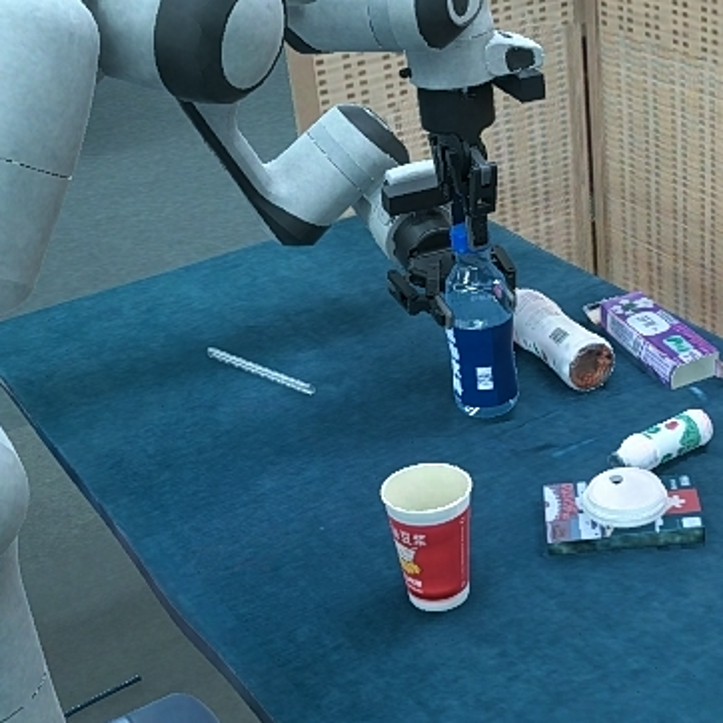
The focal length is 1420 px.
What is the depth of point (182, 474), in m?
1.500
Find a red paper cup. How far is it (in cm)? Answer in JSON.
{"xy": [436, 560], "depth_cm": 123.0}
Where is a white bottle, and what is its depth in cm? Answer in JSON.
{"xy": [536, 320], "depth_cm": 164.3}
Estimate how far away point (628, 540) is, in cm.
132.3
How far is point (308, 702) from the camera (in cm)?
116.9
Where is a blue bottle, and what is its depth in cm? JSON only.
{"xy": [482, 330], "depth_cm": 148.7}
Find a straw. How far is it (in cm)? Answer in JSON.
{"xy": [250, 366], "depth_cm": 168.9}
